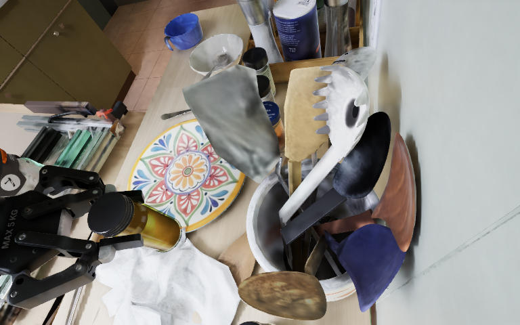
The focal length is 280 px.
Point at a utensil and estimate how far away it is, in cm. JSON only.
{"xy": [339, 99], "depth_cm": 23.4}
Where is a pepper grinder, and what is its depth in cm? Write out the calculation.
Location: (339, 28)
Opposite edges: (326, 28), (349, 28)
Size in the image = 349 - 326 = 23 px
Physical size ~ 4.6 cm
Distance from the camera = focal length * physical size / size in the image = 280 * 4.6 / 23 = 56.0 cm
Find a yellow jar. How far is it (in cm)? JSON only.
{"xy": [160, 231], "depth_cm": 31.4}
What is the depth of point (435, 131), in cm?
12.4
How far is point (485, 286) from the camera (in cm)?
7.8
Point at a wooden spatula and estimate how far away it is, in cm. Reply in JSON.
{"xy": [299, 108], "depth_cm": 24.8}
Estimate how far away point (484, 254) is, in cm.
7.9
